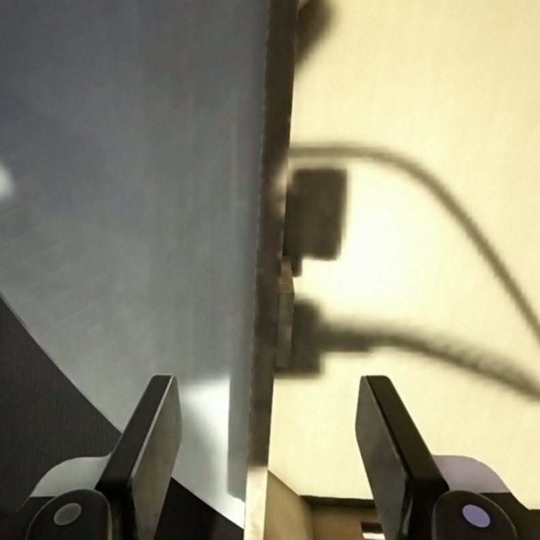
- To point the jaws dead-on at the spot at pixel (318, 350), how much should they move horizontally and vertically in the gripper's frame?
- 2.6 cm to the right; 3.0 cm down
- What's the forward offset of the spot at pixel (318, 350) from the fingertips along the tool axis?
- Approximately 7.9 cm
